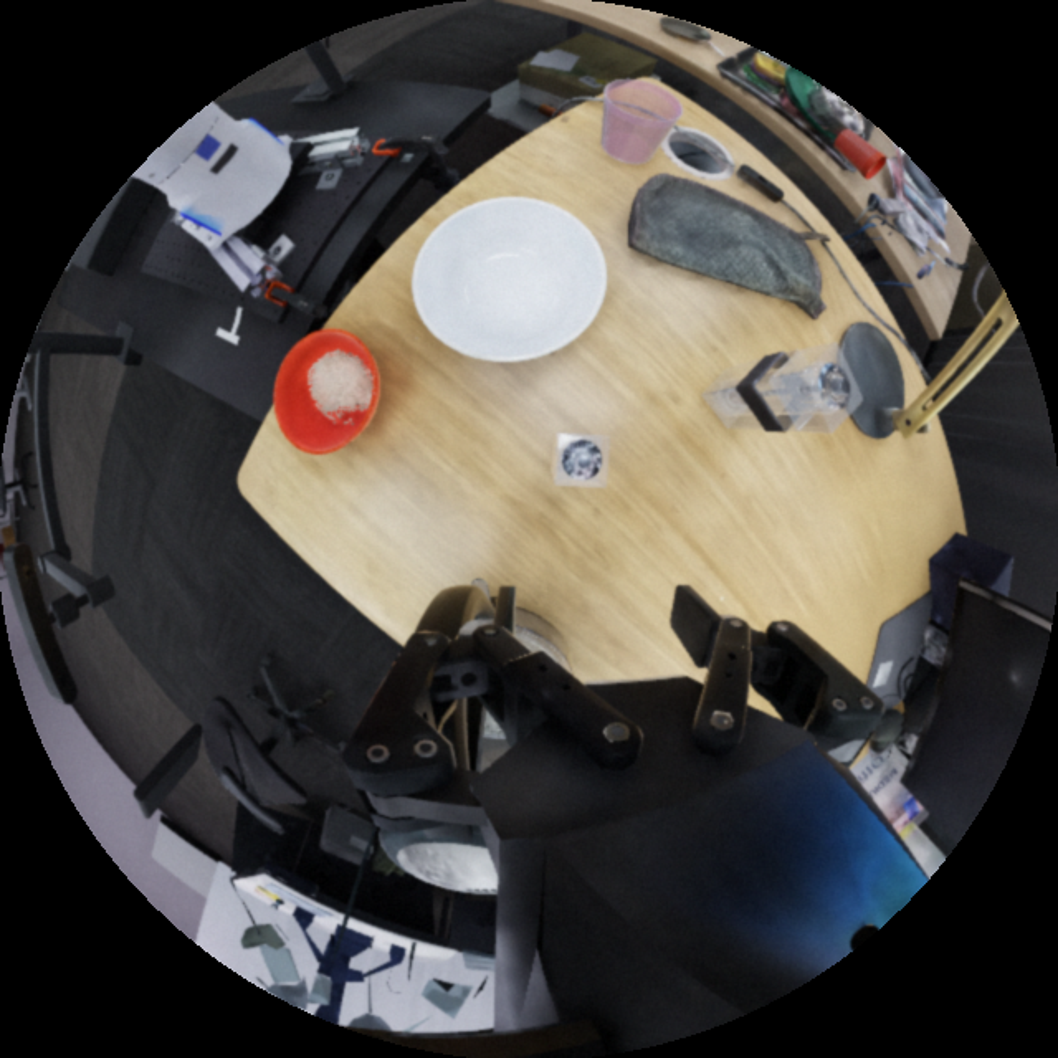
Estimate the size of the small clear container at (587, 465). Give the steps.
Physical size ≈ 3.9 cm
Edge pixels: (552, 458), (607, 461)
Size in pixels = √((607 − 552)² + (461 − 458)²) = 55 px
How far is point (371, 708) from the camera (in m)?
0.075
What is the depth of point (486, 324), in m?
0.290
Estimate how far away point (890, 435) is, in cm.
30.3
